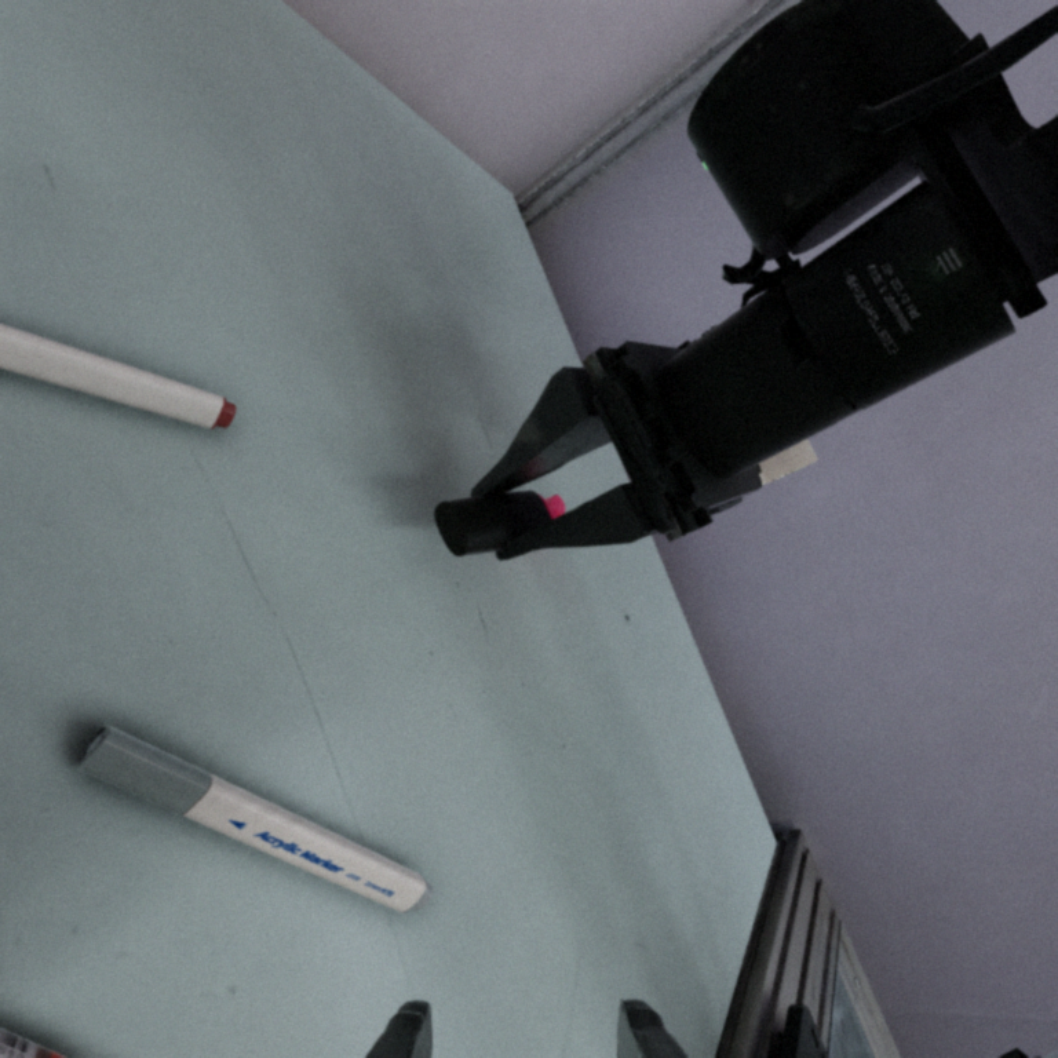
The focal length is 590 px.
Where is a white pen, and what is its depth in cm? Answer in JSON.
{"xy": [262, 821], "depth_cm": 17.3}
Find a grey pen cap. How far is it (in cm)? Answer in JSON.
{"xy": [150, 774], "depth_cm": 15.6}
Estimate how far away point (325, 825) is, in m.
0.200
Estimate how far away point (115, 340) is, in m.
0.206
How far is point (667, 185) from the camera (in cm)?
63.6
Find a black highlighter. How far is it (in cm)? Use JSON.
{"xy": [464, 522], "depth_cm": 24.6}
